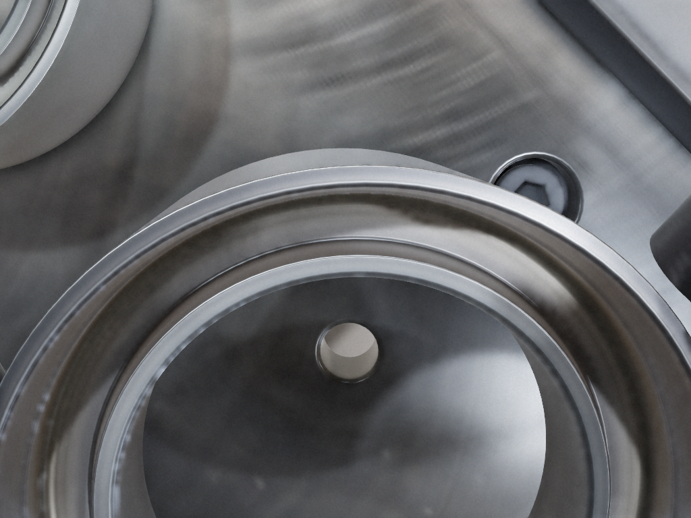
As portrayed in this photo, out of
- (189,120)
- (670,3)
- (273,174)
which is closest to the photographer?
(273,174)

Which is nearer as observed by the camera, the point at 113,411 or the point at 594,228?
the point at 113,411

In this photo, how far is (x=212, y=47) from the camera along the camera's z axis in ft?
0.424

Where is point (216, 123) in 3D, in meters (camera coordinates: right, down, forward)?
(-0.021, -0.022, 0.131)

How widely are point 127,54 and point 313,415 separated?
2.66 inches

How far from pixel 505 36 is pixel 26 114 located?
0.074 metres

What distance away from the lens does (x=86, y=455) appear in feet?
0.265

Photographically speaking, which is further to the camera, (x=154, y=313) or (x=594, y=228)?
(x=594, y=228)

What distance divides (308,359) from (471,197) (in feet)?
0.251

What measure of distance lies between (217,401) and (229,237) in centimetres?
6.8

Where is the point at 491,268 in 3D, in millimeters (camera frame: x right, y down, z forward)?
(15, 1, 80)

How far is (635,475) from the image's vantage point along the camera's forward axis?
84mm

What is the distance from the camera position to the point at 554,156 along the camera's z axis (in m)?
0.132

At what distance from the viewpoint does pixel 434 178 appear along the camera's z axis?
0.216 ft

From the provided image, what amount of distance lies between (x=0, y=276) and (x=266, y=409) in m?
0.051

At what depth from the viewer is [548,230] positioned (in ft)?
0.221

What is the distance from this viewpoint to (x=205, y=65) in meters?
0.130

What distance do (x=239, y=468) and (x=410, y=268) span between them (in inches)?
3.10

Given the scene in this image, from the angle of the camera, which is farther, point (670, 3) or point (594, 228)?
point (594, 228)

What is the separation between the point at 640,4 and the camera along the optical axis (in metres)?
0.110

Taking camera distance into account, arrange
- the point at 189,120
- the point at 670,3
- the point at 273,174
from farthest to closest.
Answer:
1. the point at 189,120
2. the point at 670,3
3. the point at 273,174

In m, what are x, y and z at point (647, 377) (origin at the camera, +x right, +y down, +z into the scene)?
(0.030, 0.012, 0.079)

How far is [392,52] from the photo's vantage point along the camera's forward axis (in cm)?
12.9
